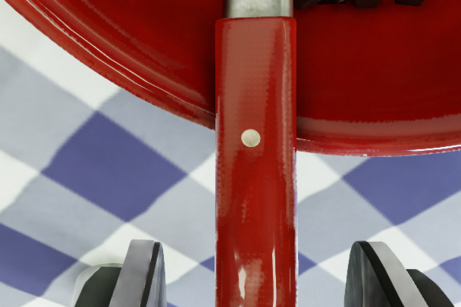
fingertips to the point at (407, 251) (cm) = 13.7
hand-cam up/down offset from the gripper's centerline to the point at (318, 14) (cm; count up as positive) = +5.2
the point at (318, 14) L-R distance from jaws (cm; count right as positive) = +1.5
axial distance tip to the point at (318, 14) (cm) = 2.8
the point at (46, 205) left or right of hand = left
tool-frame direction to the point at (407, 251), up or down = down
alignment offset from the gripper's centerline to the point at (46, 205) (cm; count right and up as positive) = [-8.0, -2.5]
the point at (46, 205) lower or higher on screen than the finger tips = higher
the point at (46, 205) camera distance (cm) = 18.0
